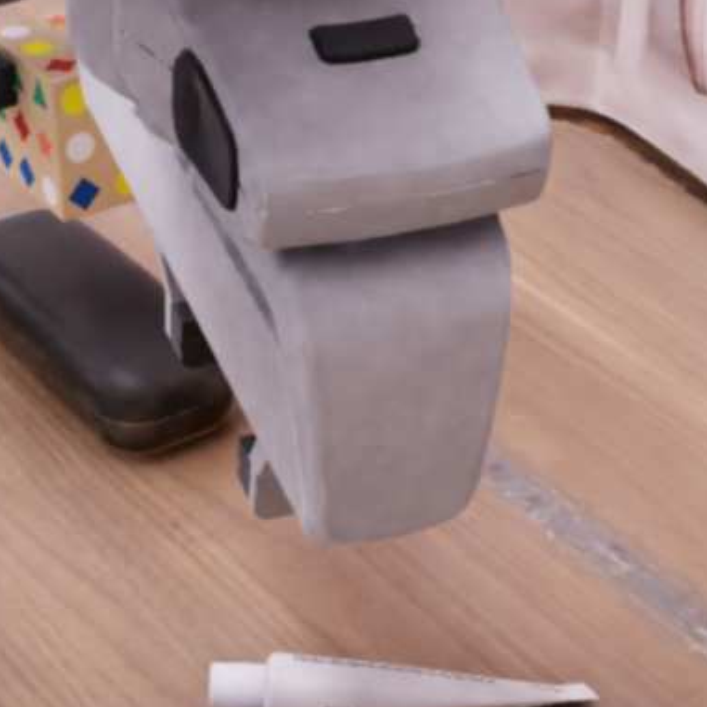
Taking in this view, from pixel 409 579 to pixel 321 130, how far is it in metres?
0.327

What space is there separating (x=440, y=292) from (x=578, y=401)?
388 millimetres

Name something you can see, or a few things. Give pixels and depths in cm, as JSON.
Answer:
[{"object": "white toothpaste tube", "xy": [412, 691], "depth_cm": 57.2}]

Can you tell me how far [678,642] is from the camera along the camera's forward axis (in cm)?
62.7

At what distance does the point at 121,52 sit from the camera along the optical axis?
1.266 feet

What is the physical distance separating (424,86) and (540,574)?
32.7cm

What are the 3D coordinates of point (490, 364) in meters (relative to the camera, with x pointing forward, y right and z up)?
(0.382, 0.028, -0.002)

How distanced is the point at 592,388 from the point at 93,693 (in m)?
0.262

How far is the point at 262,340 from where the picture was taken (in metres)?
0.406

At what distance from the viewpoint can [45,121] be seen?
665 mm

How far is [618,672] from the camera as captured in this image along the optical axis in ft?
2.015

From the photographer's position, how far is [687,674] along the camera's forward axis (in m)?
0.614

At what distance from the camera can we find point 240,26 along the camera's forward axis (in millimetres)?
362

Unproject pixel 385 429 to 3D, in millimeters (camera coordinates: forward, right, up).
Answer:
(379, 6, -16)

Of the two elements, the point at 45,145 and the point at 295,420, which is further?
the point at 45,145

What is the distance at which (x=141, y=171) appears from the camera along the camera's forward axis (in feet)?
1.569

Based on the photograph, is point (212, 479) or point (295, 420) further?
point (212, 479)
